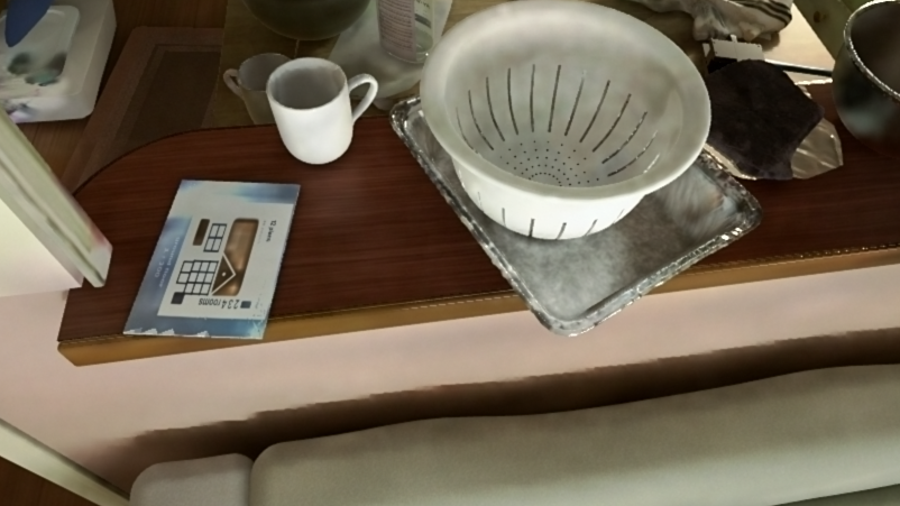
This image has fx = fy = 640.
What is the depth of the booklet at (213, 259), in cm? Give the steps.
Real size ≈ 13.2 cm
Endpoints: (157, 245), (278, 275)
Size in pixels = √((278 - 157)² + (275 - 245)²) = 125 px
Distance = focal length · real size / size in pixels = 640 · 13.2 / 125 = 67.6 cm
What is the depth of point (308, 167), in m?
0.728
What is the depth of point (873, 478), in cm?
105.5
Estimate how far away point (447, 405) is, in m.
1.062
